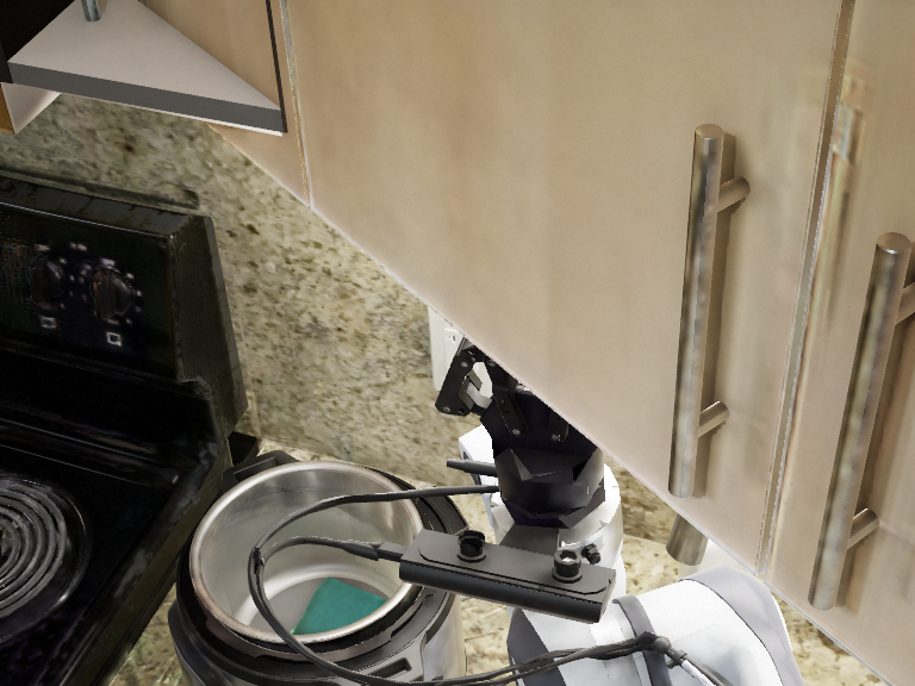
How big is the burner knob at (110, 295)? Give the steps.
True span ≈ 4.3 cm
Edges: (104, 270), (115, 313)
Apparent span = √((115 - 104)² + (313 - 270)²) = 44 px
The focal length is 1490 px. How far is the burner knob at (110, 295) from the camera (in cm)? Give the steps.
Distance from the camera = focal length · true span / apparent span = 1490 · 4.3 / 44 = 145.6 cm
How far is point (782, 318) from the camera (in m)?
0.64
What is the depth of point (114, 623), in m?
1.41
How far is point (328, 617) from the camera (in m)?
1.35
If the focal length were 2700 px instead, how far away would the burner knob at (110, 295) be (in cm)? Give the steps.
Distance from the camera = focal length · true span / apparent span = 2700 · 4.3 / 44 = 263.9 cm
